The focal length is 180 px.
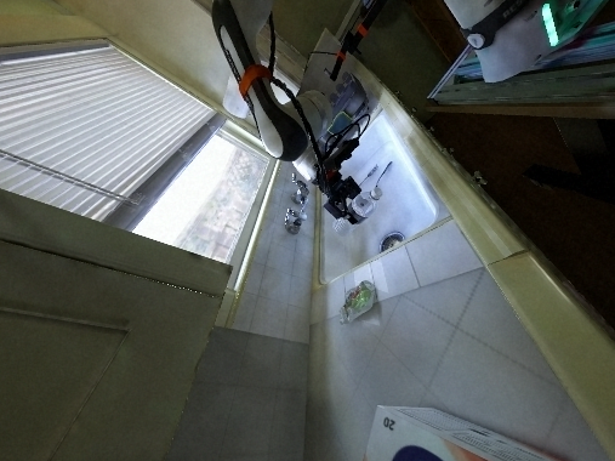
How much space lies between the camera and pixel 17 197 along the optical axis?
0.182m

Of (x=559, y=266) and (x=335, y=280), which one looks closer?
(x=335, y=280)

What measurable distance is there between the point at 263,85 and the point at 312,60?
176.2 cm

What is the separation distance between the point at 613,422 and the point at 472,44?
0.633m

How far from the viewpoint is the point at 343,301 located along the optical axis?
53.9 cm

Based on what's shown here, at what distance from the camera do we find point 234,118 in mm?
1064

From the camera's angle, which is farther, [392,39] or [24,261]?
[392,39]

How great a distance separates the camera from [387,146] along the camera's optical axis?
3.077 feet

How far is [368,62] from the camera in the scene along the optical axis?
158.2 centimetres

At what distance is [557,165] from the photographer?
937 millimetres

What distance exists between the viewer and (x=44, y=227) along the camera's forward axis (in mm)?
181

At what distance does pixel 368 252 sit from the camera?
78.8 cm

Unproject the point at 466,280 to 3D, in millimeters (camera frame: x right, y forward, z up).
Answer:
(271, 311, -86)

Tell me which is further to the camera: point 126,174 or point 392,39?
point 392,39

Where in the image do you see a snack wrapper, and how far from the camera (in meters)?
[364, 300], 0.443 meters

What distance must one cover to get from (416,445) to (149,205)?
74.7cm

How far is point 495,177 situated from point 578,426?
4.694 feet

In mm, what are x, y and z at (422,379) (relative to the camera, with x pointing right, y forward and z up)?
(194, 307, -250)
